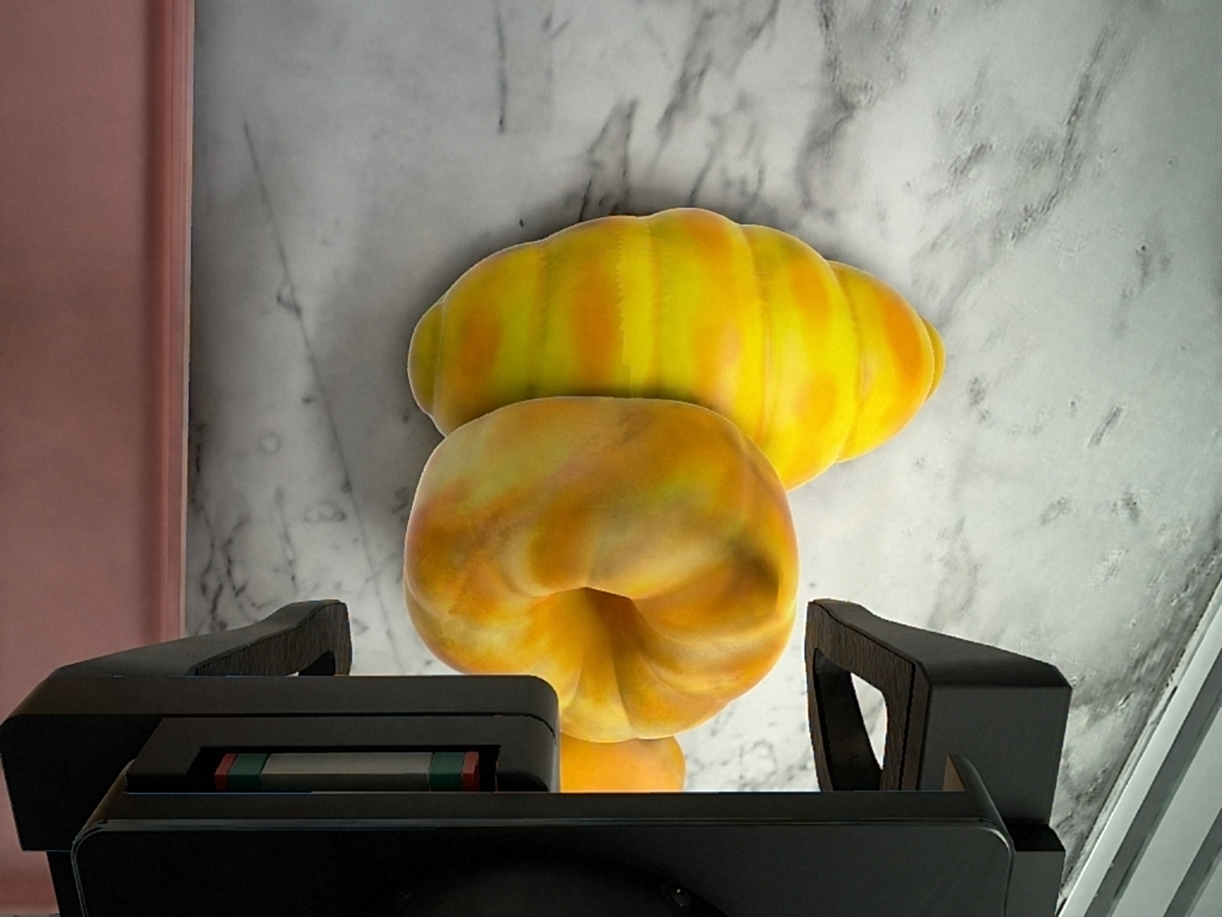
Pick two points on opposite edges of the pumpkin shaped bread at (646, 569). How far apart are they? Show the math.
Real span ≈ 8.4 cm
Opposite edges: (403, 569), (799, 569)
Span in pixels = 799 − 403 = 396 px
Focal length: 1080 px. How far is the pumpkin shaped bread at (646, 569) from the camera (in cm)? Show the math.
Distance from the camera = focal length × real span ÷ span in pixels = 1080 × 8.4 ÷ 396 = 22.9 cm
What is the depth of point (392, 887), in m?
0.116
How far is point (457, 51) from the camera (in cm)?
24.3
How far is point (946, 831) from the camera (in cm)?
11.4
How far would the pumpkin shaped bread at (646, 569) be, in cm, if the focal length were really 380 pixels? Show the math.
Distance from the camera = focal length × real span ÷ span in pixels = 380 × 8.4 ÷ 396 = 8.1 cm
